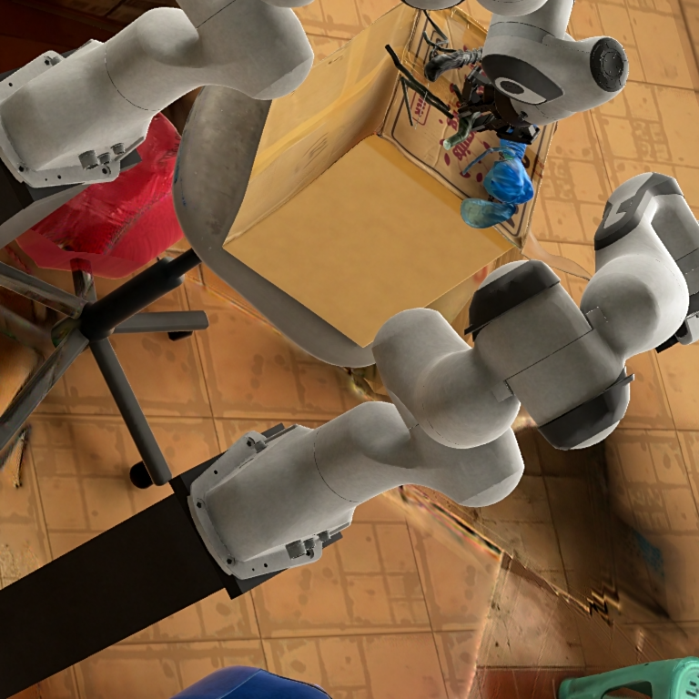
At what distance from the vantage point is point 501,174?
3.887 meters

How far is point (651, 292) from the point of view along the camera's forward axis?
10.276 ft

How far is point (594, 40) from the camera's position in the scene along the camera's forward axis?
3.570 meters

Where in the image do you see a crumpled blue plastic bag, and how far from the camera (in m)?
(507,180), 3.884 m

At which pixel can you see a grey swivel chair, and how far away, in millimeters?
(203, 163), 4084 millimeters

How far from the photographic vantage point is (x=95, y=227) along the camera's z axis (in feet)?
14.977

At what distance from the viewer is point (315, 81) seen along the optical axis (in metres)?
4.132

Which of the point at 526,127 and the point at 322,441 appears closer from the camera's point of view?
the point at 322,441

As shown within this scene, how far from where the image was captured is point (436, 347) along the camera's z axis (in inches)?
132.46

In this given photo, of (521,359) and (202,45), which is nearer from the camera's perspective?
(521,359)

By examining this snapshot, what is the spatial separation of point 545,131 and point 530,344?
1.000 m

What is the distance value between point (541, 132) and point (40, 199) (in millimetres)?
804

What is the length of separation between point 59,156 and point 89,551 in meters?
0.579

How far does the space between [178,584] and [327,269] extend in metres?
0.545

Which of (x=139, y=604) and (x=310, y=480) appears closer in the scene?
(x=310, y=480)

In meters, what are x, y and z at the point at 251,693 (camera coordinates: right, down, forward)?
(-0.156, 0.548, 4.516)

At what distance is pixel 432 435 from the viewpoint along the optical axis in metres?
3.294

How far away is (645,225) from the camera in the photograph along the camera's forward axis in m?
3.300

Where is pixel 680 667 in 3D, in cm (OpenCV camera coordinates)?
(57.4, 55.2, 492.8)
